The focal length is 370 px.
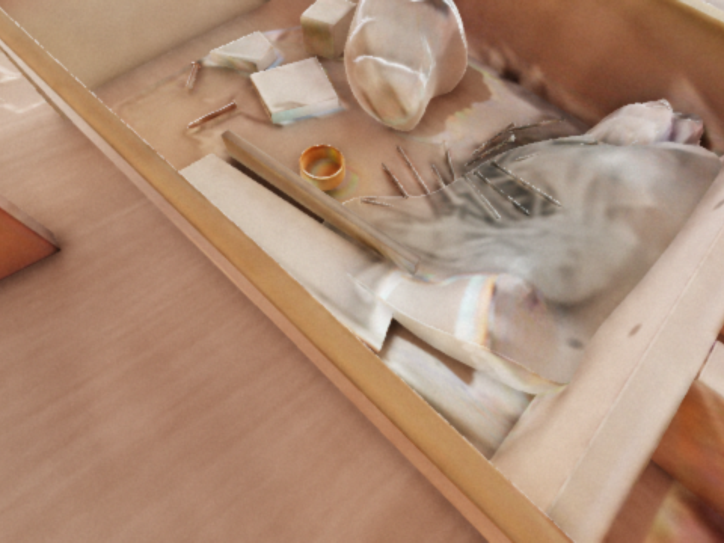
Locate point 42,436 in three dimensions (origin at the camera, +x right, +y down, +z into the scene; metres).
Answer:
(-0.152, 0.079, 0.182)

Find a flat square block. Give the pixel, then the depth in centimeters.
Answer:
(305, 98), 25.8 centimeters

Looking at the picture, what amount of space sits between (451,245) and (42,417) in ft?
0.74

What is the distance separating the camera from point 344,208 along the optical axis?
0.20 m

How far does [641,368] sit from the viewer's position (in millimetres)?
124

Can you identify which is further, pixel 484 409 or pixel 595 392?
pixel 484 409

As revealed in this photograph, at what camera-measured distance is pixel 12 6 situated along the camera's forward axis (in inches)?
8.28

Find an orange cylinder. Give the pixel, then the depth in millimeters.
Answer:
(322, 165), 241 millimeters

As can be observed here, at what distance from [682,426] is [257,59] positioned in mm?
320

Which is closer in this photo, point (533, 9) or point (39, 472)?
point (39, 472)

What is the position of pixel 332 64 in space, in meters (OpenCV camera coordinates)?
(-0.022, -0.159, 0.286)

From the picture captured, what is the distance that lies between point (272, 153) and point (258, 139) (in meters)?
0.01

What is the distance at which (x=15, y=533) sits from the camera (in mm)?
165

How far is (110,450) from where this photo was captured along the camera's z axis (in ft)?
0.59

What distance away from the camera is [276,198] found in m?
0.22

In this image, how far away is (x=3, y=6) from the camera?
0.682 feet

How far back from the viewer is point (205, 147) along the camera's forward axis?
24.7cm

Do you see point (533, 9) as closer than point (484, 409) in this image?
No

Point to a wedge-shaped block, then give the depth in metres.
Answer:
(240, 53), 0.274 metres

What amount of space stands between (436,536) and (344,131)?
0.776ft
